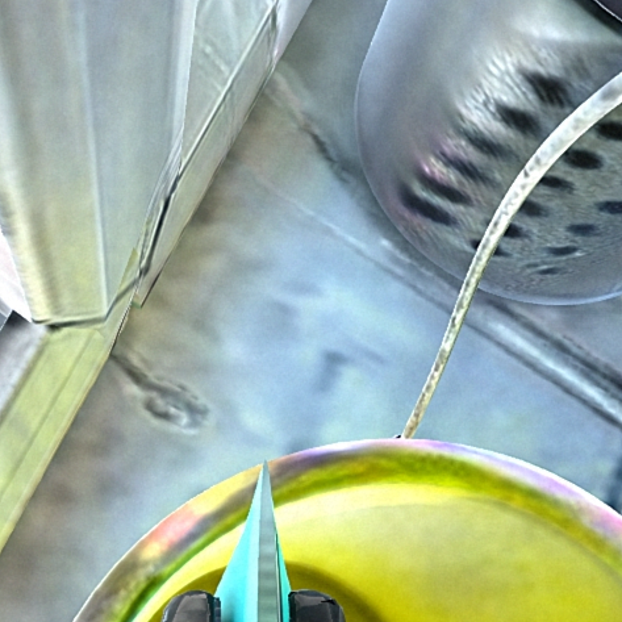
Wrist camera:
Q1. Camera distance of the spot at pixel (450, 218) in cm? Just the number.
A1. 29.2

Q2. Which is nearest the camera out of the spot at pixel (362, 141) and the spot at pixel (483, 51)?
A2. spot at pixel (483, 51)

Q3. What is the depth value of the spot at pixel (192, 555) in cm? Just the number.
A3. 15.6

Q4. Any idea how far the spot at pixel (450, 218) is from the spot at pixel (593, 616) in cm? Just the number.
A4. 13.3

